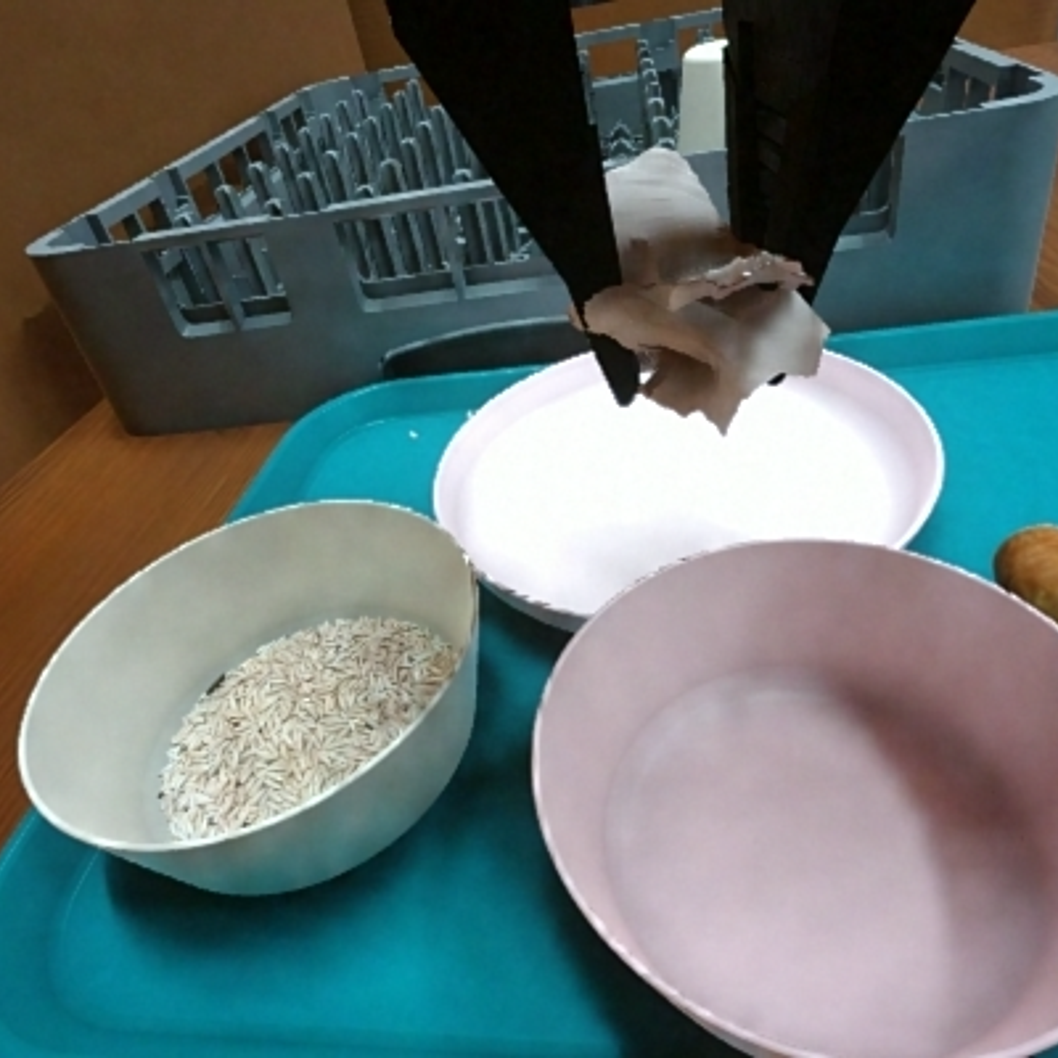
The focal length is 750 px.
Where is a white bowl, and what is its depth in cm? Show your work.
Position in the image: (104, 718)
Endpoints: (31, 696), (475, 696)
Span in pixels = 475 − 31 = 444 px
Physical span ≈ 11.8 cm
Distance from the camera = focal length × physical span / span in pixels = 750 × 11.8 / 444 = 19.9 cm
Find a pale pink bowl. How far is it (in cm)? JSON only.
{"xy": [853, 900], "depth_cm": 17.0}
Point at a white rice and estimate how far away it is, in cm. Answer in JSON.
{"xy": [302, 749], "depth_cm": 21.4}
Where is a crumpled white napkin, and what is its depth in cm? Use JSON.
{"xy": [715, 329], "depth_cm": 11.7}
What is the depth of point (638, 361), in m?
0.144
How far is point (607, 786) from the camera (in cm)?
19.2
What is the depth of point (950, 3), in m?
0.090
